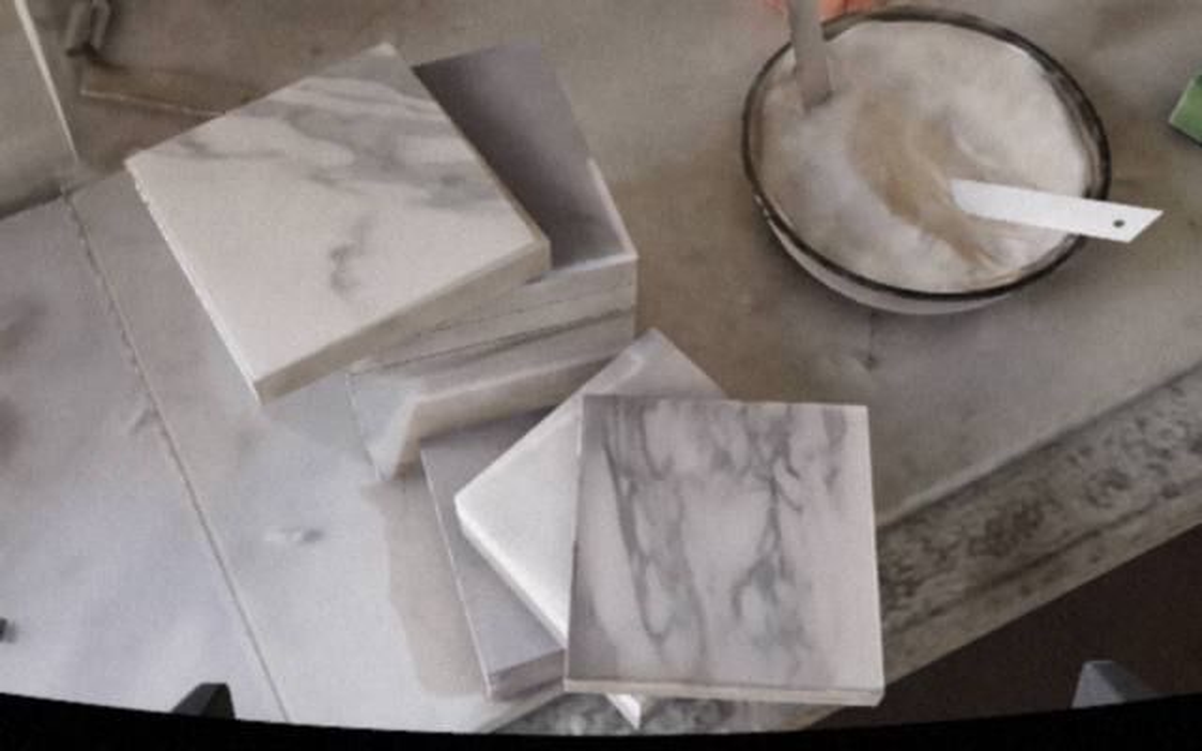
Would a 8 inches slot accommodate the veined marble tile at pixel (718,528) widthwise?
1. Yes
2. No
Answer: 1
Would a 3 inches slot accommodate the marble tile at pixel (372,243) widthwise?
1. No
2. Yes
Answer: 1
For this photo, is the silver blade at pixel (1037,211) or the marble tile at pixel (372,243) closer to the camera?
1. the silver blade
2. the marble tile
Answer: 2
